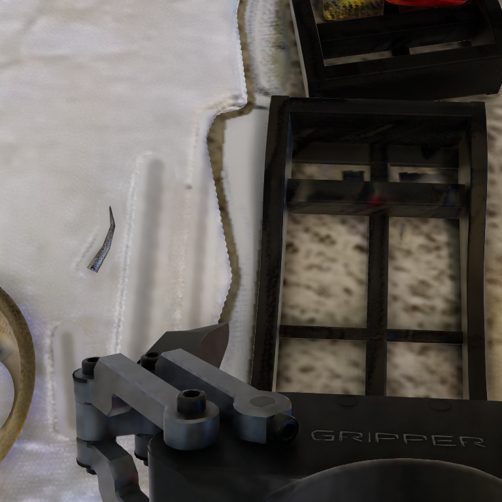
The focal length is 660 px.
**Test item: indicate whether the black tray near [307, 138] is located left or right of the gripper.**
To line up with the black tray near [307, 138], the gripper must shift left.

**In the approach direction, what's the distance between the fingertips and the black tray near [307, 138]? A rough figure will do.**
The remaining forward travel before the fingers are even with the black tray near [307, 138] is 5 centimeters.

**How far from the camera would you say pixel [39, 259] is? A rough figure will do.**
In camera coordinates, pixel [39, 259] has a depth of 26 centimeters.

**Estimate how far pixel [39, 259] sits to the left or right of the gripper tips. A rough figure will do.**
The left-right offset of pixel [39, 259] with respect to the end effector is 13 centimeters left.

